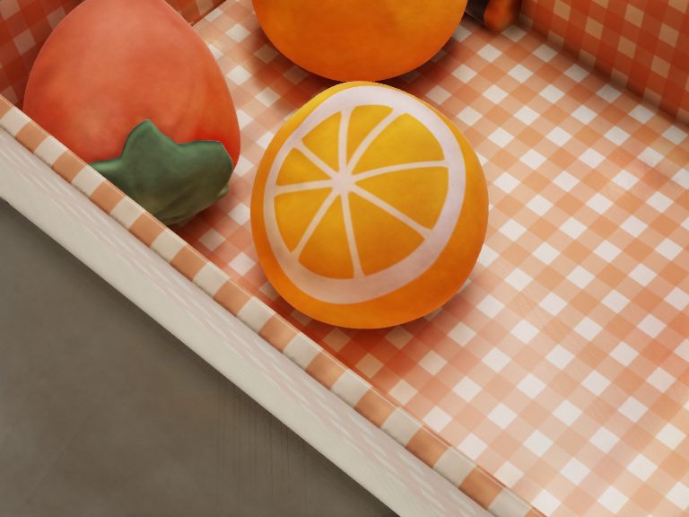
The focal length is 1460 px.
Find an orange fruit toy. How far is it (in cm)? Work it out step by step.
Position in the image: (337, 234)
Edge pixels: (314, 318), (423, 101)
Apparent size = √((423 - 314)² + (318 - 101)²) = 243 px
Real size ≈ 5.4 cm
Distance from the camera = focal length · real size / apparent size = 1460 · 5.4 / 243 = 32.4 cm
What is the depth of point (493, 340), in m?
0.340
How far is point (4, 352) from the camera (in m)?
0.351
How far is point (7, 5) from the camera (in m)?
0.354
